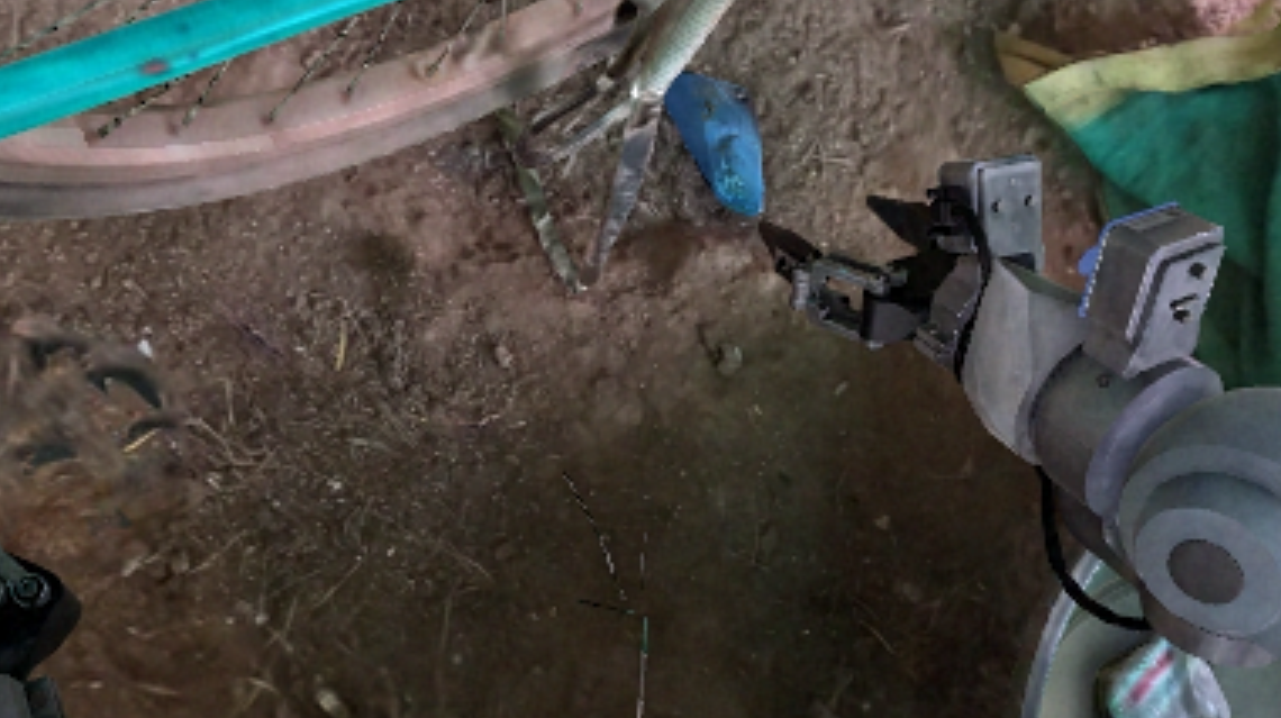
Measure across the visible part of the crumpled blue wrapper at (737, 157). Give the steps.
True size ≈ 9.1 cm
Edges: (696, 74), (761, 205)
Apparent size = √((761 − 696)² + (205 − 74)²) = 146 px
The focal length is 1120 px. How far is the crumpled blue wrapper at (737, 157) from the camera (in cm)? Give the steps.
Depth = focal length × true size / apparent size = 1120 × 9.1 / 146 = 69.8 cm
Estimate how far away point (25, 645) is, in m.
0.358
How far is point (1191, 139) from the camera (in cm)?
80.1
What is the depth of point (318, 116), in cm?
56.0
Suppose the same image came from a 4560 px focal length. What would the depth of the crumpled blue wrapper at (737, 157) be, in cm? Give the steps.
Depth = focal length × true size / apparent size = 4560 × 9.1 / 146 = 284.2 cm
